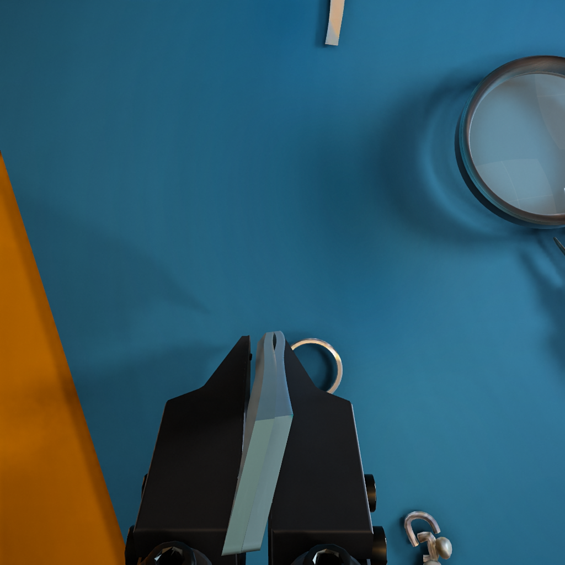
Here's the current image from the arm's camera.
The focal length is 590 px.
TCP centering move for the paper strip = Right: 2 cm, up: 7 cm
the paper strip camera range = 19 cm
the spot at (368,122) height off gripper centerline, wrist view = Up: 3 cm
the shiny ring at (337,363) camera depth = 17 cm
